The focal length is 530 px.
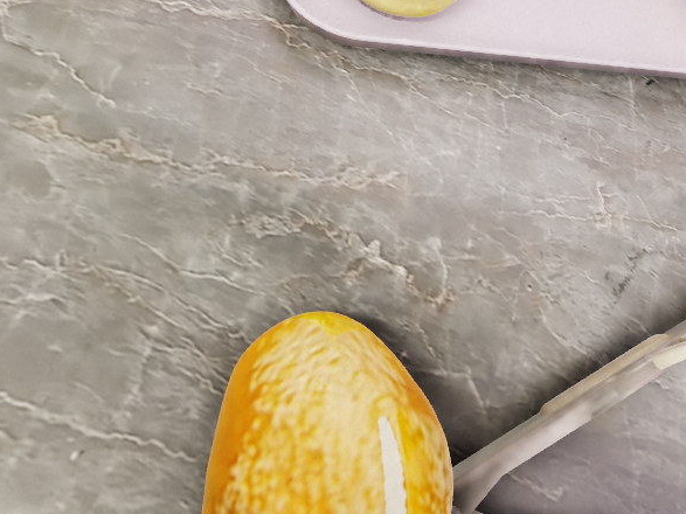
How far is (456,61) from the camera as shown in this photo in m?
0.24

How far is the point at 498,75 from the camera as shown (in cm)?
24.5

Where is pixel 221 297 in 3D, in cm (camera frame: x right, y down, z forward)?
(-4.2, 1.4, 18.4)

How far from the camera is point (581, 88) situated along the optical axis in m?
0.25

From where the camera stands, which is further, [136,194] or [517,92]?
[517,92]

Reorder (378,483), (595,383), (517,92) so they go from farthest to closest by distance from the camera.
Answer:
(517,92), (595,383), (378,483)

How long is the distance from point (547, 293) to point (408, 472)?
111 millimetres

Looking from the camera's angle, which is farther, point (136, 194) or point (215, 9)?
point (215, 9)

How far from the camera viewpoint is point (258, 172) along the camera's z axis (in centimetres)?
20.2

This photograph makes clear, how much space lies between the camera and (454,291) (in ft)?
0.68

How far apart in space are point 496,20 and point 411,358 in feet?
0.55

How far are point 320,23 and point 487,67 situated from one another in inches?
3.27

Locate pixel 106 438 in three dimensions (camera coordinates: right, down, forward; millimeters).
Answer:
(-73, 56, 163)

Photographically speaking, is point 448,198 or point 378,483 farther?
point 448,198

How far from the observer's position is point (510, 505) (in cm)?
18.5

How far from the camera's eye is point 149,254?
7.20 inches

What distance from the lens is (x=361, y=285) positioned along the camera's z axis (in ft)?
0.65

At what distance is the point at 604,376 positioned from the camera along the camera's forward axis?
0.19 m

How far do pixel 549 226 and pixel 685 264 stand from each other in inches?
2.65

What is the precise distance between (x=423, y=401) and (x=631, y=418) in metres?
0.11

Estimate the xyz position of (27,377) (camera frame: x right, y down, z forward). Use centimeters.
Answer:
(-9.7, 3.7, 16.3)

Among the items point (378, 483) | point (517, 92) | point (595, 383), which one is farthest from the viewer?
point (517, 92)

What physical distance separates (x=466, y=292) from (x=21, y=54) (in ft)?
0.62
